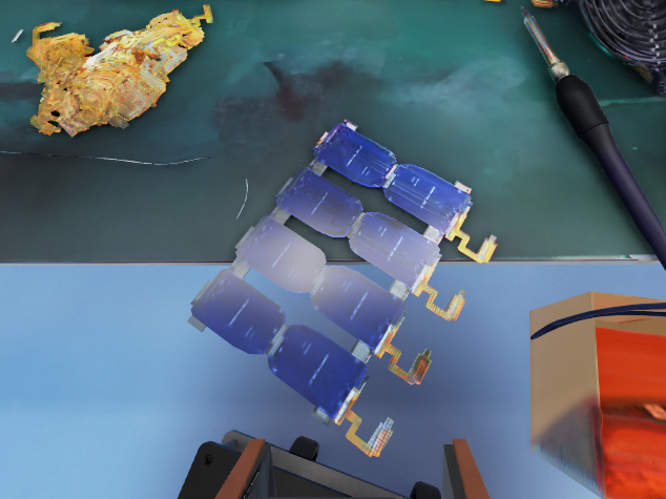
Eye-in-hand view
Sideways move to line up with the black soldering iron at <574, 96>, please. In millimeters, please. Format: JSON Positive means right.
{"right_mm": 139}
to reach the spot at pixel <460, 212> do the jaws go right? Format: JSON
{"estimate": true}
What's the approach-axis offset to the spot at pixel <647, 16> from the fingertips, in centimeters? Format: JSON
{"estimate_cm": 18.7}
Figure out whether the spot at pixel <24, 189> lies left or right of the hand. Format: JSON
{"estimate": "left"}
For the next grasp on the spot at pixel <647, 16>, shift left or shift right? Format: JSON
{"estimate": "right"}
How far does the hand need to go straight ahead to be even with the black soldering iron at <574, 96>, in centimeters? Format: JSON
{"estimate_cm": 16.5}
